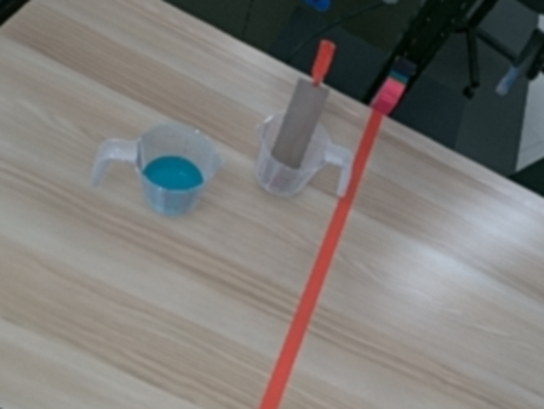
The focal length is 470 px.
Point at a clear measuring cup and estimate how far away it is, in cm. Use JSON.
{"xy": [185, 174], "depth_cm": 59.8}
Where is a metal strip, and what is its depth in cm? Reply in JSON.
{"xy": [299, 117], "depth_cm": 61.7}
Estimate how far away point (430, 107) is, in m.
1.173
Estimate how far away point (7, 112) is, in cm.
59.5
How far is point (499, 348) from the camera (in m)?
0.656
